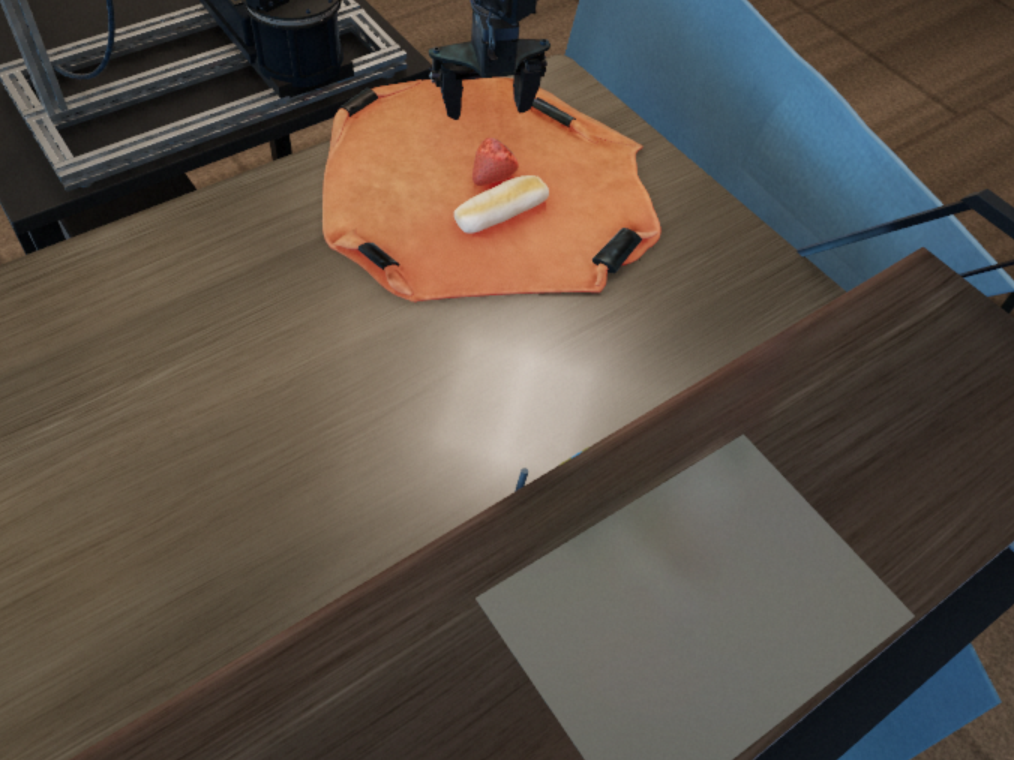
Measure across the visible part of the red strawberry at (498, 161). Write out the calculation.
True span ≈ 4.1 cm
Opposite edges: (474, 161), (518, 161)
Apparent span = 518 - 474 = 44 px
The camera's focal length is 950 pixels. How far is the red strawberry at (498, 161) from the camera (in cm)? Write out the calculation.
Distance from the camera = focal length × true span / apparent span = 950 × 4.1 / 44 = 88.5 cm
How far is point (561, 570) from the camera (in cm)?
55.6
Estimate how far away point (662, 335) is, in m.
0.792
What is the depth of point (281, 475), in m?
0.689
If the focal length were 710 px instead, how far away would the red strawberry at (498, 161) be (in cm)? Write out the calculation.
Distance from the camera = focal length × true span / apparent span = 710 × 4.1 / 44 = 66.2 cm
